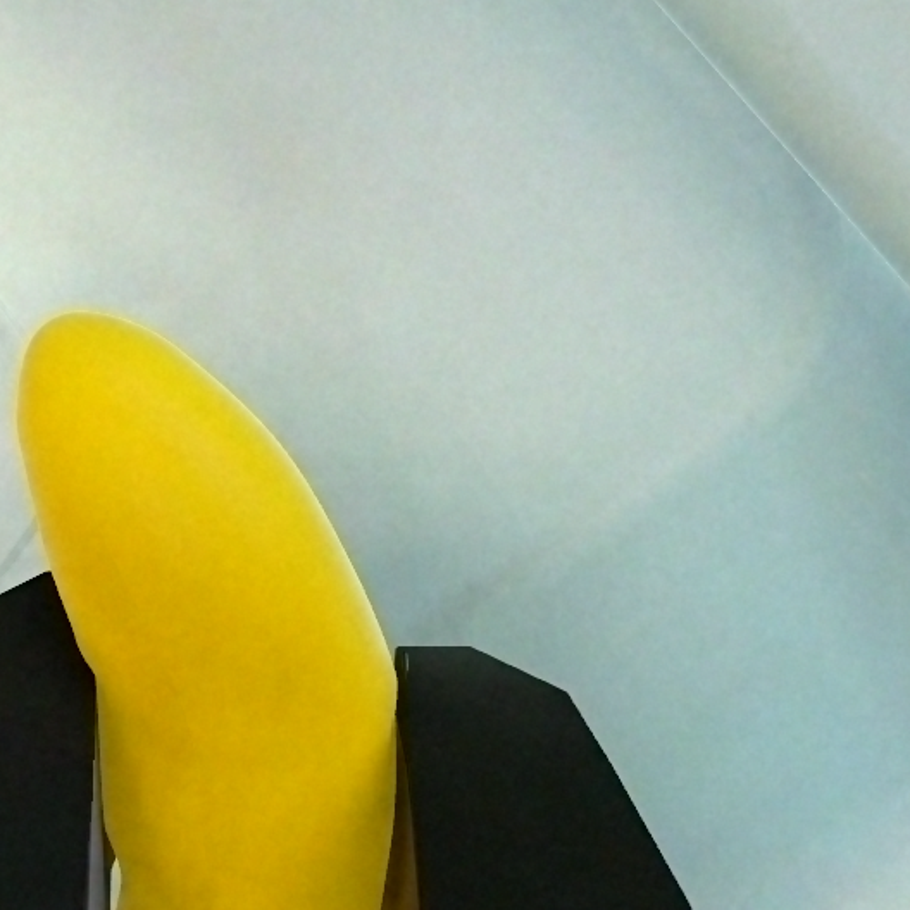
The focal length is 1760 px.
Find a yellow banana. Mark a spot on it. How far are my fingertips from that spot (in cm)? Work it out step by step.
Where the fingertips would meet: pixel (247, 725), depth: about 13.6 cm
Yellow banana: pixel (218, 548), depth: about 11.1 cm
Forward = object depth - fingertip depth = 11.1 - 13.6 = -2.5 cm
Right of the fingertips: about -0.2 cm
Down from the fingertips: about -1.6 cm
Distance = sqrt(forward^2 + right^2 + down^2) = sqrt((-2.5)^2 + (-0.2)^2 + (-1.6)^2) = 3.0 cm
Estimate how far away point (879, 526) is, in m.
0.167
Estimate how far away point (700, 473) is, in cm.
19.3
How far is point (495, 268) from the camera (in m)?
0.183
